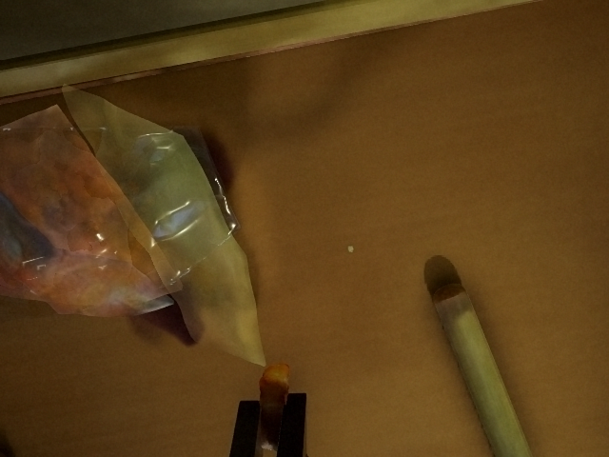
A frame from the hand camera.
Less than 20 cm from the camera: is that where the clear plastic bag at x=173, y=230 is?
Yep.
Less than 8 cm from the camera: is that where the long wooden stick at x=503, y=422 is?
Nope.
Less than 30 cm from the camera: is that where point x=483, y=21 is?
Yep.
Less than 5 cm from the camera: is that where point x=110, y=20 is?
Nope.
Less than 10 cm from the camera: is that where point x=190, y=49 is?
Nope.
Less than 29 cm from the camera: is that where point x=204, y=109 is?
Yep.
